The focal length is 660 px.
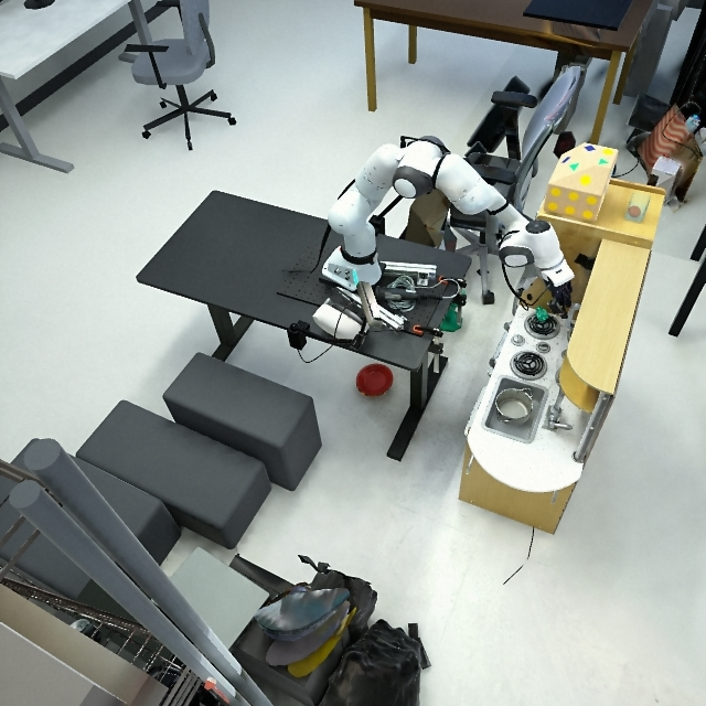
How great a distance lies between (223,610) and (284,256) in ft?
4.433

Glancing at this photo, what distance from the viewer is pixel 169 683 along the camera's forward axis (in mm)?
1554

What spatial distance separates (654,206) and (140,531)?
215.5 cm

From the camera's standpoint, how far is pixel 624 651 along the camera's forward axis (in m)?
2.324

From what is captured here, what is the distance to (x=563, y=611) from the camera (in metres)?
2.420

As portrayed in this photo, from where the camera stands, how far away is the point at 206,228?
2797 mm

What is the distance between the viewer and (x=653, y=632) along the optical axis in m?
2.356

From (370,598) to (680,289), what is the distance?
2295 mm

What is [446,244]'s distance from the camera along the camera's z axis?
3396mm

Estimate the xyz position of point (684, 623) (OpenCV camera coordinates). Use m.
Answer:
(1.197, 0.978, 2.368)

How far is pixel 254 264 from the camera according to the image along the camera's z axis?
104.12 inches

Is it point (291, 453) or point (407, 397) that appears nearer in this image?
point (291, 453)

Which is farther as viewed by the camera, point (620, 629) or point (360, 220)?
point (620, 629)

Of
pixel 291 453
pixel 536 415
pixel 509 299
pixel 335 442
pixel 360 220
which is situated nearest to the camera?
pixel 360 220

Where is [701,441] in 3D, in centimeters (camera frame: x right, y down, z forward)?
(149.2, 38.1, 281.2)

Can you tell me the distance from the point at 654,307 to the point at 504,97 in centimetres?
127.7

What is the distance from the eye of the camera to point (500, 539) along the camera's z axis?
2603 mm
